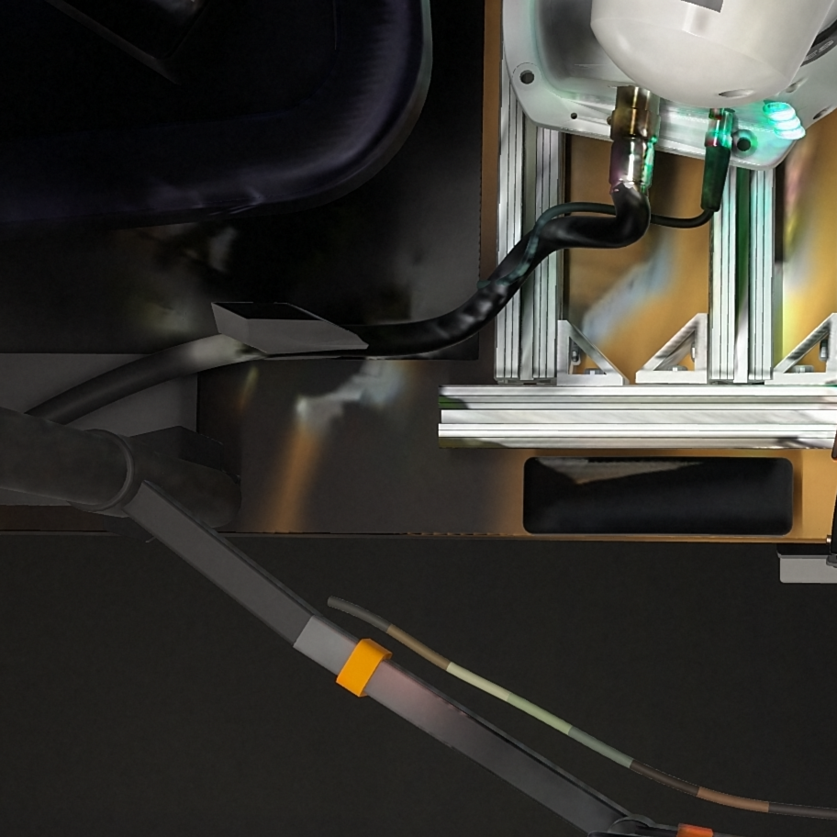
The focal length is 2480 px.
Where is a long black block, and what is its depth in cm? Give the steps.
Location: (752, 512)
Endpoints: (523, 495), (792, 497)
Size in the image = √((792 - 523)² + (497 - 495)²) = 269 px
Physical size ≈ 15.6 cm
Distance from the camera = focal length · physical size / size in the image = 2480 · 15.6 / 269 = 143.8 cm
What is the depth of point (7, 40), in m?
1.320
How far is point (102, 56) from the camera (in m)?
1.314
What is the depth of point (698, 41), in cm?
107.3
